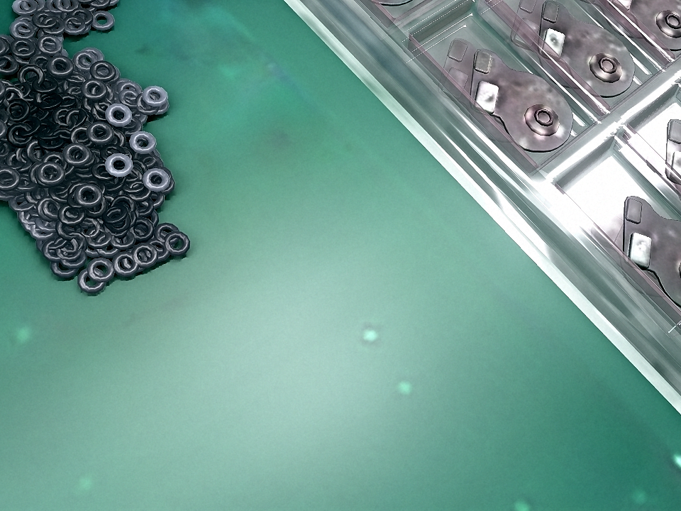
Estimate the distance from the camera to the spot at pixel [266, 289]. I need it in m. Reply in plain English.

Maybe 0.213 m.

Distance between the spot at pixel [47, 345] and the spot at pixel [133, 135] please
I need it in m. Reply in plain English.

approx 0.046 m

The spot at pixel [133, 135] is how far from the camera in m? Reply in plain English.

Maybe 0.214 m.

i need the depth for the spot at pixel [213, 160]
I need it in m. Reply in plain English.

It's about 0.223 m away.

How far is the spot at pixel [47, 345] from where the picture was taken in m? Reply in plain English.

0.196 m, roughly.

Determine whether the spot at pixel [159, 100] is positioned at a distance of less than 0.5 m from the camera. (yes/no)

Yes

